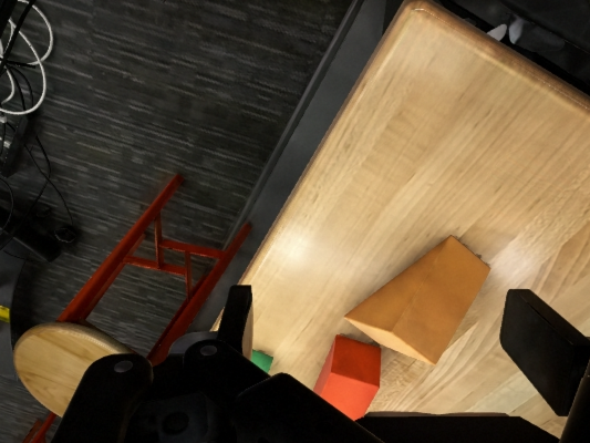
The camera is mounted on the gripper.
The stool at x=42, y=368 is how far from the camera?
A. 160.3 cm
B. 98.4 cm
B.
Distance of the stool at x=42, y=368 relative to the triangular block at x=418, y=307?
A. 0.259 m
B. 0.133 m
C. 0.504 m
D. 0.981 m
D.
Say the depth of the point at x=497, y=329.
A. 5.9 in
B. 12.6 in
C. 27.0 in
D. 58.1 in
B.
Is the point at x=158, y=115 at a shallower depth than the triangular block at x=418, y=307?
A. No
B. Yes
A.
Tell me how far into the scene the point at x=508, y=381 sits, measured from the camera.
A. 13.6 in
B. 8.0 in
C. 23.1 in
A.
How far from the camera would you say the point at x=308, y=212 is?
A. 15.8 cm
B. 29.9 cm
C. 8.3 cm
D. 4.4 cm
B.
